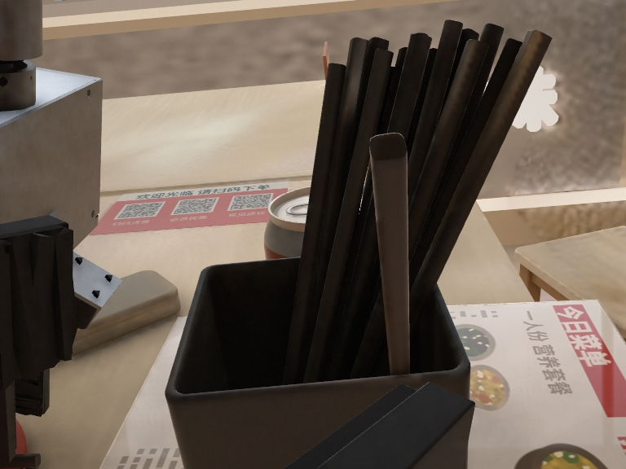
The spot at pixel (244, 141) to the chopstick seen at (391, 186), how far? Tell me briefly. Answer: Around 0.849 metres.
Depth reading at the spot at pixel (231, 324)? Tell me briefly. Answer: About 0.273 metres.
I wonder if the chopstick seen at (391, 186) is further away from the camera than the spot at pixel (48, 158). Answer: no
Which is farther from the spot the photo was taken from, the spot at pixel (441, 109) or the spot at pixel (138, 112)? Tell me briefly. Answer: The spot at pixel (138, 112) is the farther one.
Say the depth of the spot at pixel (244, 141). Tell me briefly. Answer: The spot at pixel (244, 141) sits about 0.954 metres away.
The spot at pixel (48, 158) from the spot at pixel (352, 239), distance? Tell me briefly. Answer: I get 0.143 metres.
